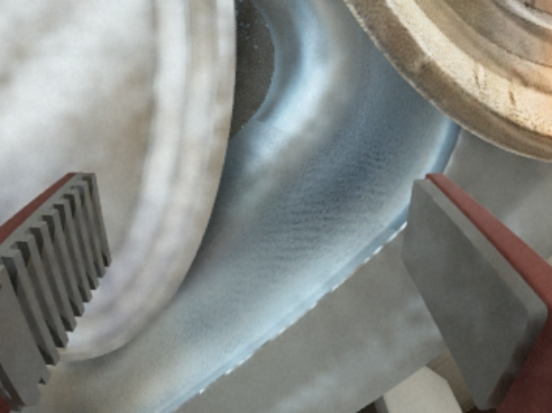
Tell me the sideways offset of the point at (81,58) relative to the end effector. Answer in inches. I'd say 4.5 in left.
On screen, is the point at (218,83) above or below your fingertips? In the picture, the point at (218,83) is above the fingertips.
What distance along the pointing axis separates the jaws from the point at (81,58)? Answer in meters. Looks like 0.171 m.
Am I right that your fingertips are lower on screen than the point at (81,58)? Yes.
